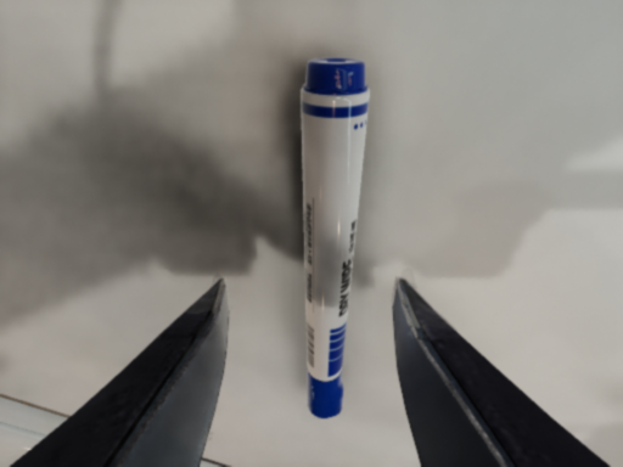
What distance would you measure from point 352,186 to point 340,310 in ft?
0.147

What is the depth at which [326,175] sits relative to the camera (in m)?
0.075

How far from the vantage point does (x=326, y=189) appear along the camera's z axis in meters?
0.077

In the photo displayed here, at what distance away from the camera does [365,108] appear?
70 millimetres

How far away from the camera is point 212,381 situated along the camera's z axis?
2.77 inches

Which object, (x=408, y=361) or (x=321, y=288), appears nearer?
(x=408, y=361)

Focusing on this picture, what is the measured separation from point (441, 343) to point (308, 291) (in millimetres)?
48

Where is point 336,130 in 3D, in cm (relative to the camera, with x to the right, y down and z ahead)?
(0.5, -2.2, 6.9)

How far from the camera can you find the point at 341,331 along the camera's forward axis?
111mm

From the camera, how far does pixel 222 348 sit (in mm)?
76

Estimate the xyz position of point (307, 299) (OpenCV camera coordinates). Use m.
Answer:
(-0.001, 0.022, 0.106)

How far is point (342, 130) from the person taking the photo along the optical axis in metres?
0.069

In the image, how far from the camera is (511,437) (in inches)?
1.75

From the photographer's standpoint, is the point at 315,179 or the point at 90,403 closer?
the point at 90,403

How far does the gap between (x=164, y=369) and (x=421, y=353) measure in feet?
0.157

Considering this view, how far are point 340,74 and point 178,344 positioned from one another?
62mm

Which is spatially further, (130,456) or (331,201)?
(331,201)
